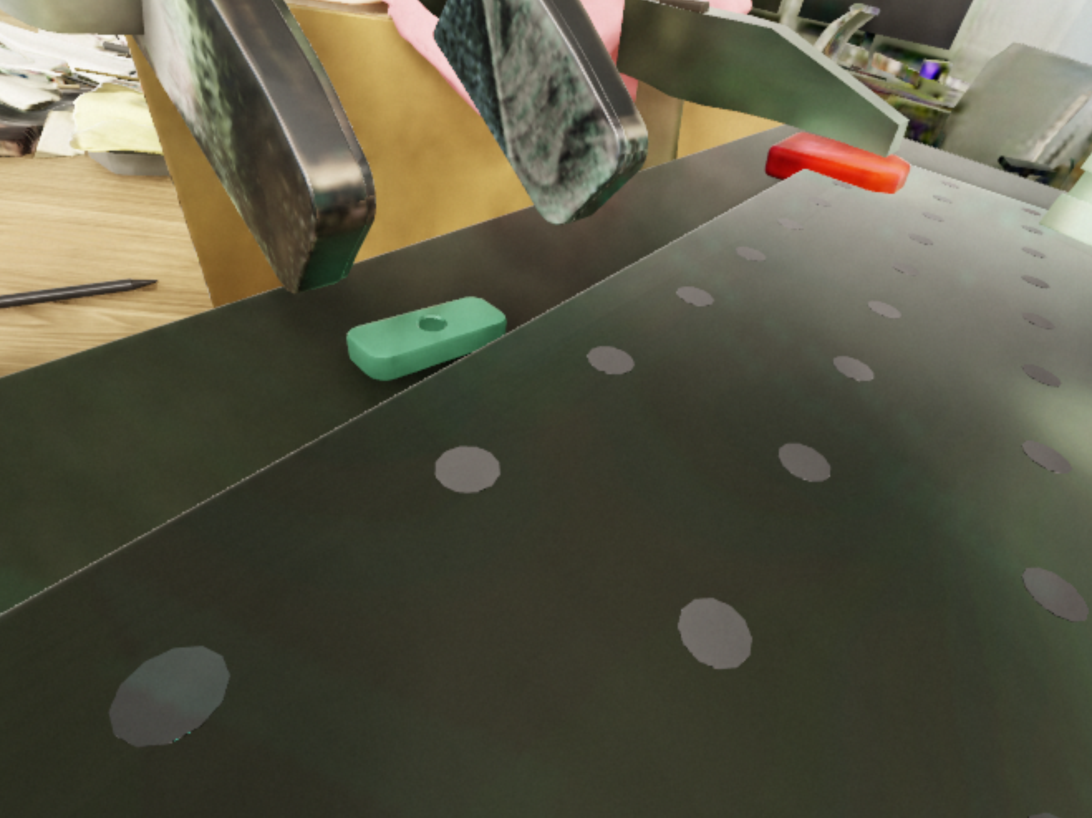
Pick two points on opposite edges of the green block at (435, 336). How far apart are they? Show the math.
True size ≈ 2.3 cm
Endpoints: (350, 359), (505, 318)
Apparent size = √((505 − 350)² + (359 − 318)²) = 160 px
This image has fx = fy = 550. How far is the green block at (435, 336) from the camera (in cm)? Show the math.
Depth = focal length × true size / apparent size = 550 × 2.3 / 160 = 7.9 cm
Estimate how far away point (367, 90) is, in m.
0.327
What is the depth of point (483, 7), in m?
0.078
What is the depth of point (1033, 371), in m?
0.089
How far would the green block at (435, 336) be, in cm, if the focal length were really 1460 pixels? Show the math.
Depth = focal length × true size / apparent size = 1460 × 2.3 / 160 = 21.0 cm
